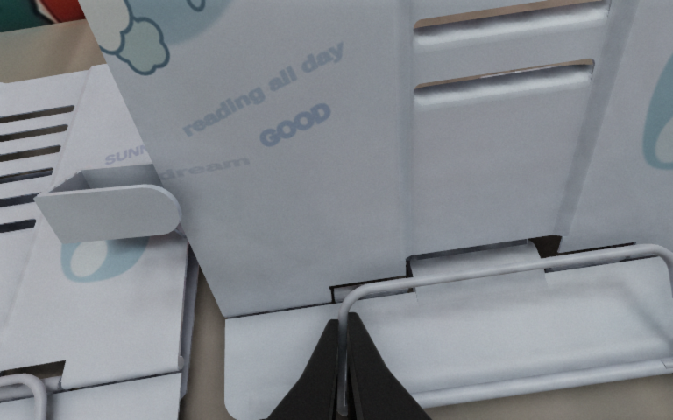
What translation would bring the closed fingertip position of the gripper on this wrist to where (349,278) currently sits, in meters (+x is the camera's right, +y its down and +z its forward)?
(0.003, -0.015, 0.012)

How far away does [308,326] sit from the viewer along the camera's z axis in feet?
0.414

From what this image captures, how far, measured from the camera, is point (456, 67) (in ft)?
0.289

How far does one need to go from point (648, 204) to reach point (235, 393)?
0.165m

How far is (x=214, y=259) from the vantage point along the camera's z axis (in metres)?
0.113

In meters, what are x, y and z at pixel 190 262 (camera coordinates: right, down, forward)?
(-0.068, 0.025, 0.149)

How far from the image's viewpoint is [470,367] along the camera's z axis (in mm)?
116

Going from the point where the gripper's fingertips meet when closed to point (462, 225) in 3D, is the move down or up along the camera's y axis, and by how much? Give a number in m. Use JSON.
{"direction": "up", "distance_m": 0.036}

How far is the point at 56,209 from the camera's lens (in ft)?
0.278

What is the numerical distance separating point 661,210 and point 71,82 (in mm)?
312

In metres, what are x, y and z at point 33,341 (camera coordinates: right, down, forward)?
(-0.120, 0.052, 0.127)

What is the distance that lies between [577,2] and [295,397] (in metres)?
0.320

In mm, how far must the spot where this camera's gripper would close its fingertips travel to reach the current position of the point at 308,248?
30

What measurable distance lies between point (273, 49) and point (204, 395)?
12.4 cm

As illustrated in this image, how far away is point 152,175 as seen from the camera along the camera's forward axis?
0.100 meters

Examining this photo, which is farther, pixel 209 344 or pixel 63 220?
pixel 209 344

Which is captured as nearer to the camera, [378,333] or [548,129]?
[548,129]

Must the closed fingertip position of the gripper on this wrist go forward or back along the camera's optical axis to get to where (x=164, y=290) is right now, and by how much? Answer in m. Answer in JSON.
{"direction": "forward", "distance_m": 0.022}

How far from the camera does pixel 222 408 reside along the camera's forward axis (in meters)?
0.119

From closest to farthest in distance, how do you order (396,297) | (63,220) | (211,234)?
(63,220) < (211,234) < (396,297)

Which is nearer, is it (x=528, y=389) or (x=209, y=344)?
(x=528, y=389)

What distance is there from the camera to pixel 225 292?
0.121 metres

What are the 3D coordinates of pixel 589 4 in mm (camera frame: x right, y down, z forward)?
(68, -55, 86)

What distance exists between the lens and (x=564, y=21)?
8.5 cm

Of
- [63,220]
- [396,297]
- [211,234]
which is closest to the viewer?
[63,220]

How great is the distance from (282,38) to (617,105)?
99 mm

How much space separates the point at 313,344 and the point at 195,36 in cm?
10.8
